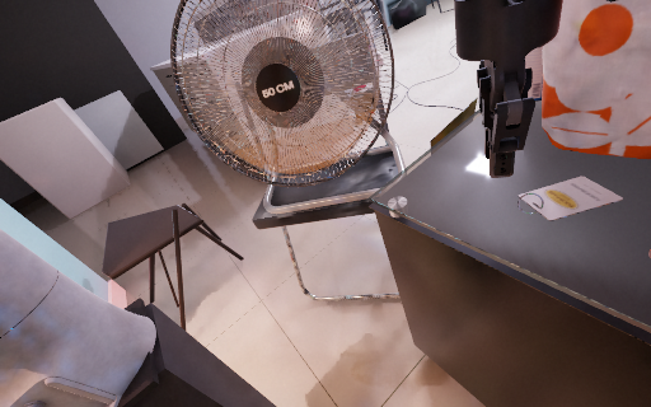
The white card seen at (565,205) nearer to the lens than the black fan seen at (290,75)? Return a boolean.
True
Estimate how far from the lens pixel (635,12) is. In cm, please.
28.8 cm.
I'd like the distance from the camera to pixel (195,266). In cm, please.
151.8 cm.
